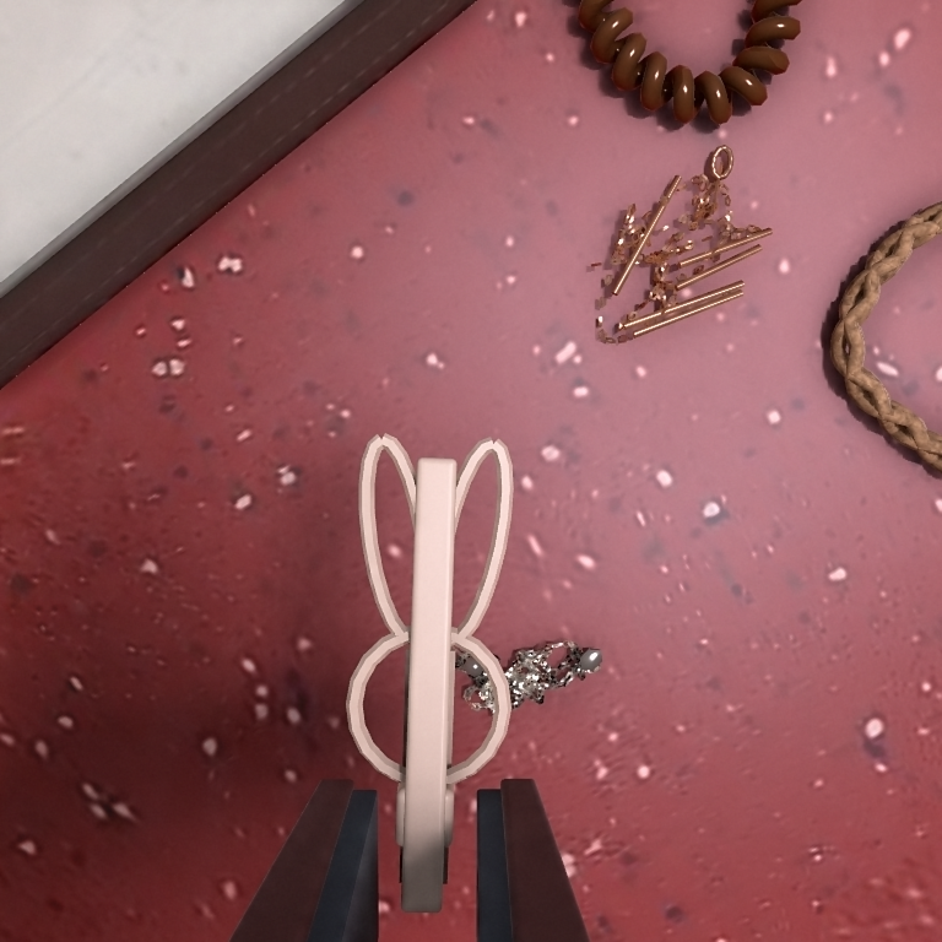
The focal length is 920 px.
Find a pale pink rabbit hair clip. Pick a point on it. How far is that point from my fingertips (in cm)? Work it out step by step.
Where the fingertips would meet: pixel (426, 871), depth: about 11.3 cm
Pale pink rabbit hair clip: pixel (436, 512), depth: about 10.9 cm
Forward = object depth - fingertip depth = 10.9 - 11.3 = -0.4 cm
Right of the fingertips: about 0.1 cm
Down from the fingertips: about -4.4 cm
Total distance = sqrt(forward^2 + right^2 + down^2) = sqrt((-0.4)^2 + 0.1^2 + (-4.4)^2) = 4.4 cm
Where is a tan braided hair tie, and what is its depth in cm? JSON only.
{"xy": [915, 433], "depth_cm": 18.4}
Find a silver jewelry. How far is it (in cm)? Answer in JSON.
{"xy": [586, 661], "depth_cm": 19.1}
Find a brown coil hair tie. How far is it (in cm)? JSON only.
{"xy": [628, 71], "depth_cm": 17.7}
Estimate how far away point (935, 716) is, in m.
0.196
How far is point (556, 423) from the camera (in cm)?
19.1
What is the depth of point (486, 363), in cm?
19.0
